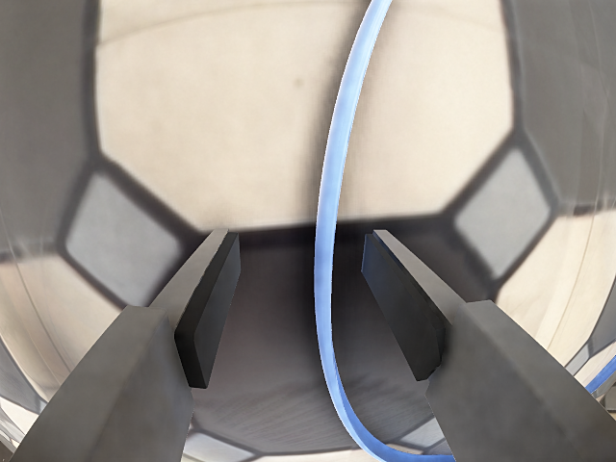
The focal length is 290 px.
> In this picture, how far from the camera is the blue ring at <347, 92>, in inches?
2.4 in
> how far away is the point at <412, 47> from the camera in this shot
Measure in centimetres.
7.3 cm
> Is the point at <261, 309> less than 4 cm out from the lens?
No
